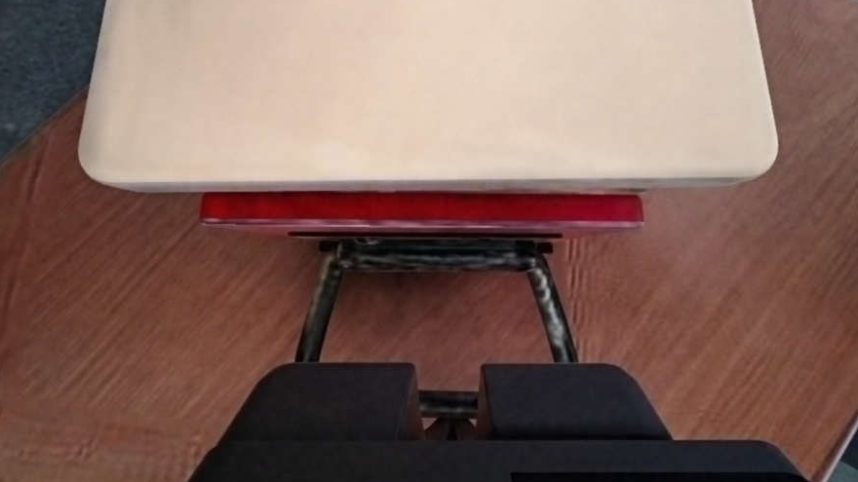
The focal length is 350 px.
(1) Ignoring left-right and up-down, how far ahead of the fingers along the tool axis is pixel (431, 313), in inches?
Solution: 1.3 in.
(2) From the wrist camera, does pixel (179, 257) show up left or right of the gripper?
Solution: Left.
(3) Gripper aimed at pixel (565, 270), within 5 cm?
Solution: No.
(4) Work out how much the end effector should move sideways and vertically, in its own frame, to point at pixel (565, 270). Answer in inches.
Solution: Right by 2.1 in, up by 1.7 in.
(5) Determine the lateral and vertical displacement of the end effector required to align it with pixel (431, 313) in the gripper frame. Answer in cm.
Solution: Left by 1.0 cm, up by 2.6 cm.
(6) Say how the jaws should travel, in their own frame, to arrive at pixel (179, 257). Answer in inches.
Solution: Left by 5.1 in, up by 1.9 in, forward by 1.7 in.
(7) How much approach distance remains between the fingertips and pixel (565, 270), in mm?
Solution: 42 mm.
